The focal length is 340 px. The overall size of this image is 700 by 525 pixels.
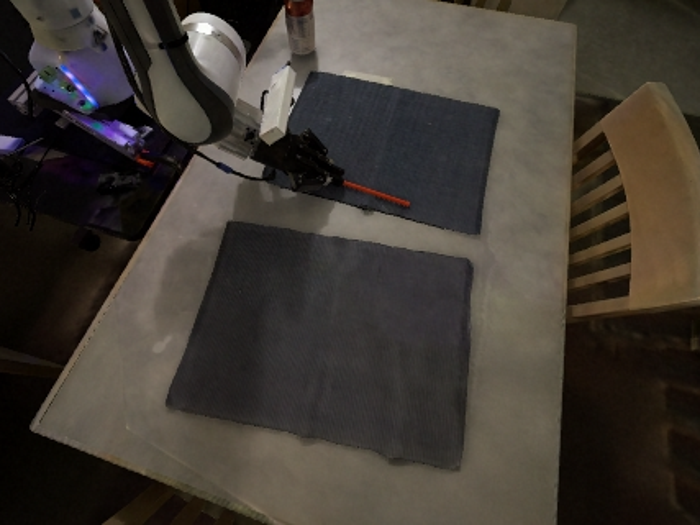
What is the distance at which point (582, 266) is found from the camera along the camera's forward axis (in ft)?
4.732

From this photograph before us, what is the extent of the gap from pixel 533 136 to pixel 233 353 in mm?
730

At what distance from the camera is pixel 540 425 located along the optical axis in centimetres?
50.6

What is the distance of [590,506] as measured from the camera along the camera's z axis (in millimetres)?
1107

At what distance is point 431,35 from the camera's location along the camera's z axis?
853 mm

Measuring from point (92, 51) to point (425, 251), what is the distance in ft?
2.302

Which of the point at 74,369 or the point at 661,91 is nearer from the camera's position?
the point at 74,369

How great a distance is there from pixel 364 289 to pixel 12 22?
1.220m

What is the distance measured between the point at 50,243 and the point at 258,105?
132.4cm

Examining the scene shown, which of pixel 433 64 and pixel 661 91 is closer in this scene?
pixel 661 91

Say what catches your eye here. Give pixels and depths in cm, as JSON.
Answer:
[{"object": "dark grey placemat", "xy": [266, 360], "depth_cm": 52.6}, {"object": "chair", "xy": [676, 255], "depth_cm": 52.0}, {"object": "dark blue placemat", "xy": [382, 132], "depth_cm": 71.9}]

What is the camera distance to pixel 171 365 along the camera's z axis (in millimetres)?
521

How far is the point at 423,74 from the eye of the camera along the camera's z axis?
79.6cm

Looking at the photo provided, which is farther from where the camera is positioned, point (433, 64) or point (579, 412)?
point (579, 412)

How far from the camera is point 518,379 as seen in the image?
20.88 inches

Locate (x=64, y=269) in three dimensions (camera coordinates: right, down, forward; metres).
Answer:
(-1.211, 0.032, 1.370)

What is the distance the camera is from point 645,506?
3.652ft

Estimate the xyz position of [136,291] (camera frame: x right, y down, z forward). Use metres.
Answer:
(-0.372, 0.050, 0.568)
